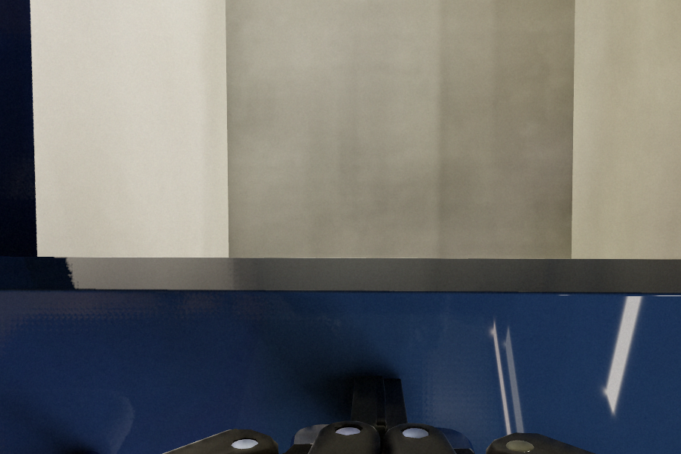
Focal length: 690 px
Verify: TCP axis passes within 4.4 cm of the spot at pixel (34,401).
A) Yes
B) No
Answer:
B) No
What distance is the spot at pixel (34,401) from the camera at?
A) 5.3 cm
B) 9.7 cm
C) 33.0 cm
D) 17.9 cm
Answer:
D) 17.9 cm
